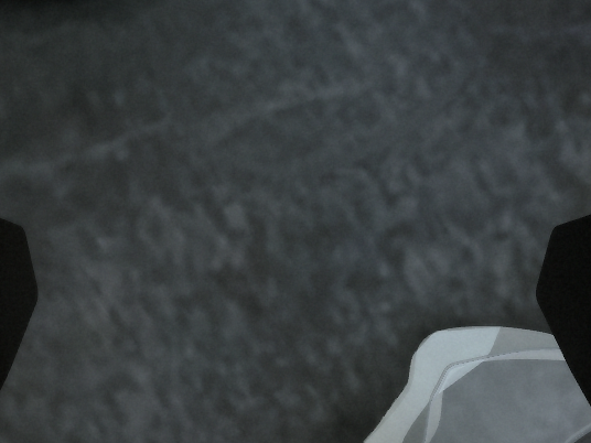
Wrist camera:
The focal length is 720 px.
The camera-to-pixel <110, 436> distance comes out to 14.8 centimeters.
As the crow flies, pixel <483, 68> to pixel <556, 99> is 1.5 centimeters.
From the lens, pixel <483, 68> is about 14.2 centimeters away.
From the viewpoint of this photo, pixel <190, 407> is 14.7 centimeters away.
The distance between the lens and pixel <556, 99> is 14.1 centimeters.
